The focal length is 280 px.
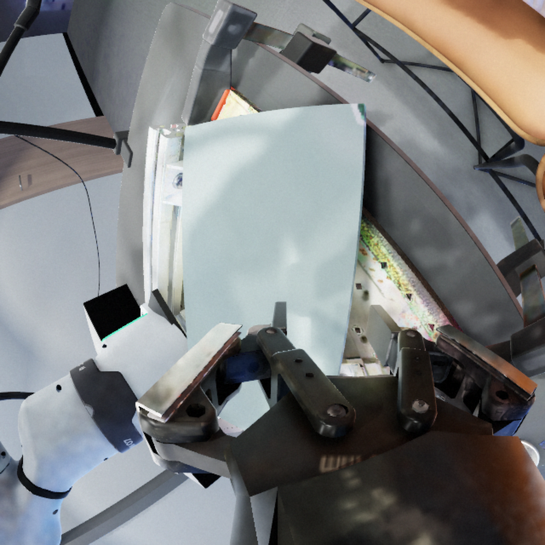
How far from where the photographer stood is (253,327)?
135 millimetres

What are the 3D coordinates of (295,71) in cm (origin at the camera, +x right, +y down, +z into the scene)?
(1.6, -13.9, 15.8)

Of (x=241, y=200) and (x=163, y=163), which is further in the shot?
(x=163, y=163)

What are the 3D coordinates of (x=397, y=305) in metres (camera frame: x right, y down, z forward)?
(0.080, 0.021, 0.168)

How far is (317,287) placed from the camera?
0.581ft

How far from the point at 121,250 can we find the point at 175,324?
1.061 feet

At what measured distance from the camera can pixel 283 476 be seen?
0.05 metres

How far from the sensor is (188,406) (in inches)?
2.86

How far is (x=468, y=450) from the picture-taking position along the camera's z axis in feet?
0.10

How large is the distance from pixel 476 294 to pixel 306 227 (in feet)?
0.38

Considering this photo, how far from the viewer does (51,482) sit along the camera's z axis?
0.16 metres

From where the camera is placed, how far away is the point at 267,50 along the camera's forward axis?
163 millimetres

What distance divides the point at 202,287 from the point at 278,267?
0.08m

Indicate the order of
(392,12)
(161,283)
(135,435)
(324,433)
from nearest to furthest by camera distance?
1. (324,433)
2. (392,12)
3. (135,435)
4. (161,283)

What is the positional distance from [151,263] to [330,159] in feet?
0.85

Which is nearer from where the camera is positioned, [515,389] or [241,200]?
[515,389]

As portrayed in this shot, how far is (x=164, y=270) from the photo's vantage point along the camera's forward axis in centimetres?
31.2

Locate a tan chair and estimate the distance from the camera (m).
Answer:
(534, 163), 0.149 m
